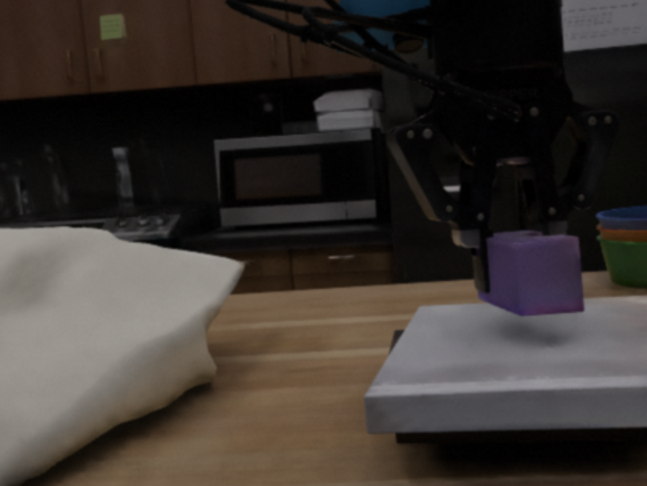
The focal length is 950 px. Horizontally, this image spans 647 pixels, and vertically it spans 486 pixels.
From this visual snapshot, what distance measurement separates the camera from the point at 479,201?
1.764 ft

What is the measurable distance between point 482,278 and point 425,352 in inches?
2.49

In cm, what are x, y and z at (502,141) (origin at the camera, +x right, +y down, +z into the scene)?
(10.2, -5.7, 54.0)

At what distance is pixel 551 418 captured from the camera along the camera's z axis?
0.423m

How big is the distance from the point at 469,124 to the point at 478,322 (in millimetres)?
122

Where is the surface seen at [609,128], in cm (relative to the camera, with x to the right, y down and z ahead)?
(16.5, -6.6, 54.7)

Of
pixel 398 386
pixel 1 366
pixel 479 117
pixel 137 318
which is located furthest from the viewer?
pixel 137 318

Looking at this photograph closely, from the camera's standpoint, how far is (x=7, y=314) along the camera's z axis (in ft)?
2.289

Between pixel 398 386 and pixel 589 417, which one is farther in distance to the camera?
pixel 398 386

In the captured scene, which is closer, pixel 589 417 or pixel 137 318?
pixel 589 417

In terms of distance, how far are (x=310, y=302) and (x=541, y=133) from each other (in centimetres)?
48.1

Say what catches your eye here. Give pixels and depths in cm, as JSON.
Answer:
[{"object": "white rectangular slab", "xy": [637, 373], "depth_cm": 43.4}, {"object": "white shopping bag", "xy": [76, 330], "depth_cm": 67.3}, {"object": "blue bowl", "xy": [630, 215], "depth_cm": 97.4}, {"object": "purple block", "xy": [543, 280], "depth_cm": 49.8}]

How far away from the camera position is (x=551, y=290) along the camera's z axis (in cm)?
49.8

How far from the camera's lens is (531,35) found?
0.512m

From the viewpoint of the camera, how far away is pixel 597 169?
54.7 centimetres

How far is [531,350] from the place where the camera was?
49.4 cm

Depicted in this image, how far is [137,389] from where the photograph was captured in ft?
1.888

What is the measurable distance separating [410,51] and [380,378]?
0.807 ft
